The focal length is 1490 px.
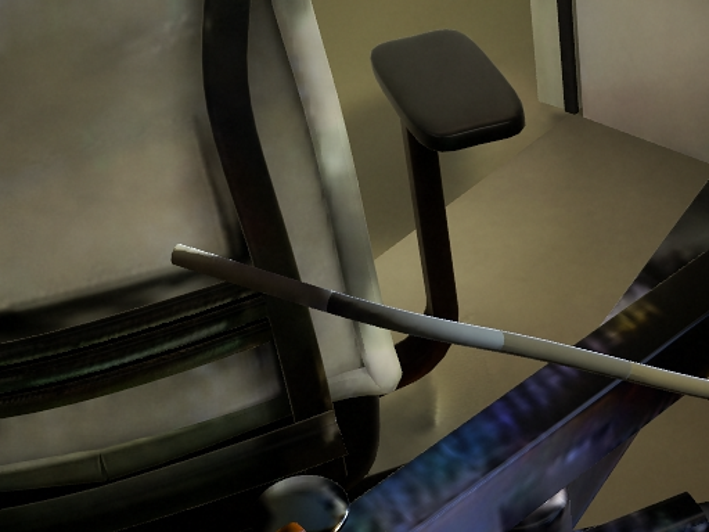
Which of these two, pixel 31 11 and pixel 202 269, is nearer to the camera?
pixel 202 269

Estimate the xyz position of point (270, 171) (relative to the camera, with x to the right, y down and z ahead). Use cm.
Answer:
(-6.1, -6.9, 108.1)

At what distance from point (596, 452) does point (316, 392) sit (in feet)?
2.29

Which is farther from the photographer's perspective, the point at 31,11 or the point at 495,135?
the point at 495,135

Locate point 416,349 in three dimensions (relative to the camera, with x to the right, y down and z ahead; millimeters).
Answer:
(60, 82, 1458)

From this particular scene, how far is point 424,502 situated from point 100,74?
673 mm

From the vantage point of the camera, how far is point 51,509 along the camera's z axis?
1.04 m

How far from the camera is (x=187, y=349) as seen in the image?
3.456 feet

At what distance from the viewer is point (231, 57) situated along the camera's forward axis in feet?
3.15

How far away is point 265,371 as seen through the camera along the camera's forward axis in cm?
112.9

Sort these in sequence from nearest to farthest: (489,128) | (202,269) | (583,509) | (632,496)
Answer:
(202,269), (583,509), (489,128), (632,496)

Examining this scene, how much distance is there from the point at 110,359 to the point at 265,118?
202 millimetres

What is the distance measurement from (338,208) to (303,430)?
0.542ft

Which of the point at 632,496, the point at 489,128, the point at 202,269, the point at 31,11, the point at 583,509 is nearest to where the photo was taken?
the point at 202,269

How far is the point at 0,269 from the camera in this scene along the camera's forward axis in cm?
106.6

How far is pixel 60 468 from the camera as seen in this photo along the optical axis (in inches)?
43.76

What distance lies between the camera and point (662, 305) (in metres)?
0.41

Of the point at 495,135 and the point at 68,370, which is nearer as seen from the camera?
the point at 68,370

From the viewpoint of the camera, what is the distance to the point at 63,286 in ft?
3.54

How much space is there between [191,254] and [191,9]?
2.279ft

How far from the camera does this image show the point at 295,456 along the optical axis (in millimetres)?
1060

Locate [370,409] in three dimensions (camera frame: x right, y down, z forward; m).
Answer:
(0.013, 0.120, 1.241)

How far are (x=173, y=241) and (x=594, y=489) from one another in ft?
2.24
